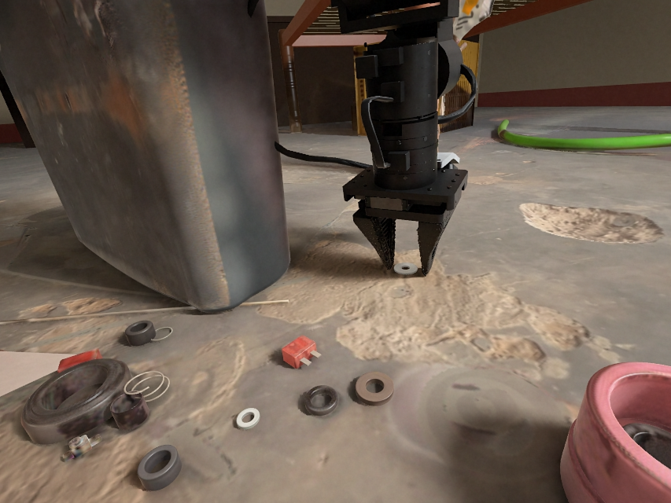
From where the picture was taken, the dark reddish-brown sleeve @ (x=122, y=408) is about 21 centimetres away.
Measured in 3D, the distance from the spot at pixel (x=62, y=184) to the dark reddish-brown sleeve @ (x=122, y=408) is 34 centimetres.
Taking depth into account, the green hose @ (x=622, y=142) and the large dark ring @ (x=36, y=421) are 116 centimetres apart.
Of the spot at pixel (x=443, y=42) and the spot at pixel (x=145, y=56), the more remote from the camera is the spot at pixel (x=443, y=42).
